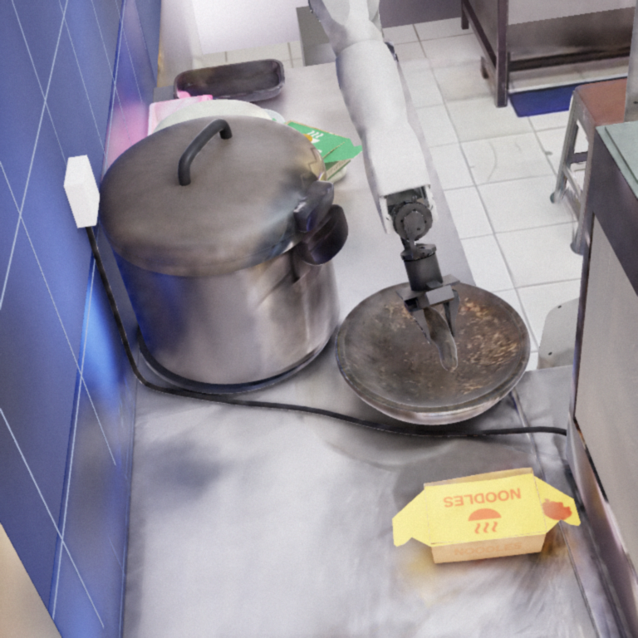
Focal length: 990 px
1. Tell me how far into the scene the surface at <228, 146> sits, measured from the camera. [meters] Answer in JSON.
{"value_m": 1.8}
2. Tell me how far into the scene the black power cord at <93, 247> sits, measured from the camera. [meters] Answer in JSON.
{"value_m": 1.7}
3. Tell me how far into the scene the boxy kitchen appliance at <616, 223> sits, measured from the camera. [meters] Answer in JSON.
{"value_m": 1.2}
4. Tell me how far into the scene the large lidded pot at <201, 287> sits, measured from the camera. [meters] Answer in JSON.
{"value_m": 1.7}
